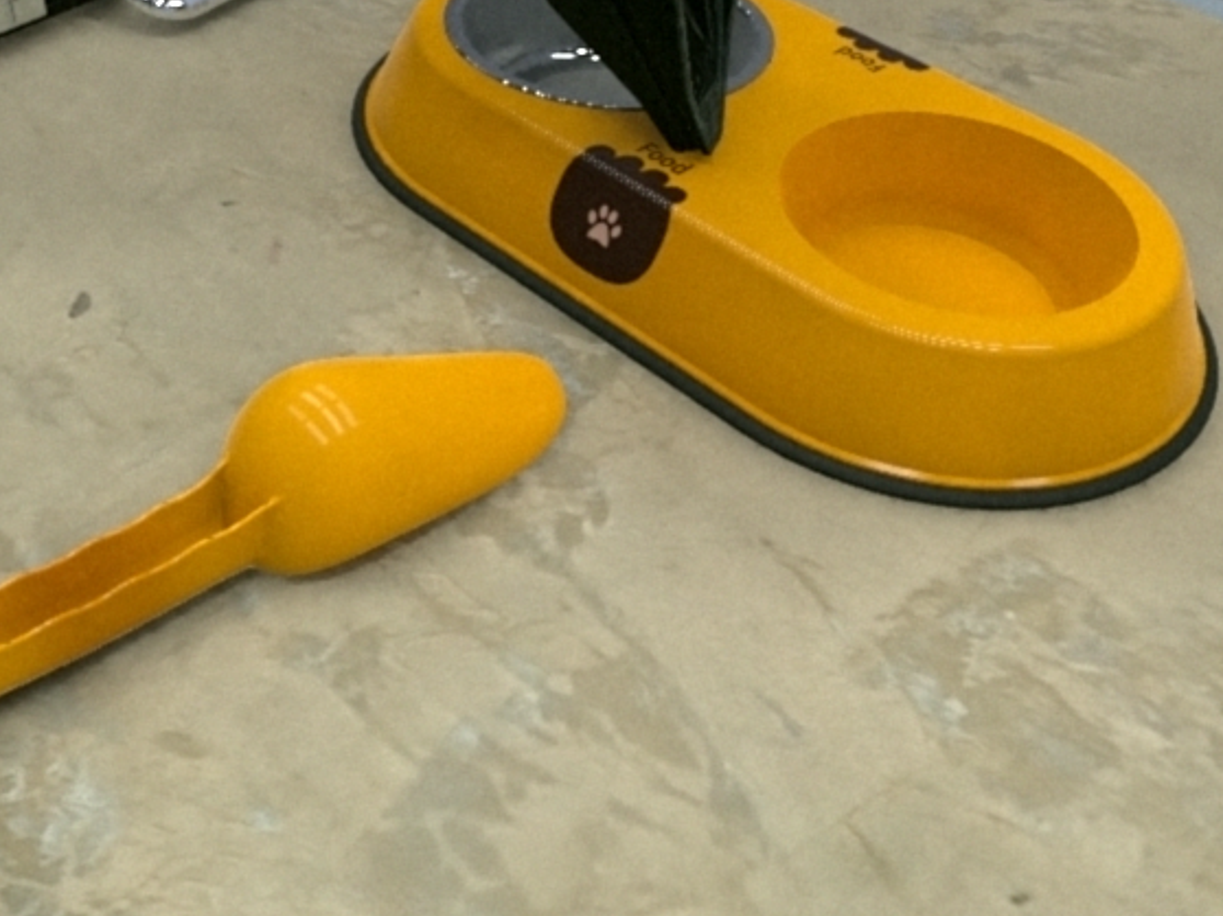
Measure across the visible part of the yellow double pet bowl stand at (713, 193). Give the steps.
Real span: about 33.2 cm
Edge pixels: (394, 42), (1204, 427)
Span in the image = sqrt((1204 - 394)^2 + (427 - 42)^2) = 897 px
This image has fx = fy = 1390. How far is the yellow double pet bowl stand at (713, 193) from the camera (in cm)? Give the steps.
Distance = focal length * real span / span in the image = 1390 * 33.2 / 897 = 51.4 cm
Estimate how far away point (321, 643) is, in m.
0.38
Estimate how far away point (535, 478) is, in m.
0.44
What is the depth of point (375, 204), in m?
0.54
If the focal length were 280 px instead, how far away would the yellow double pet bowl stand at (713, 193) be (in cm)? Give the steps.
Distance = focal length * real span / span in the image = 280 * 33.2 / 897 = 10.4 cm
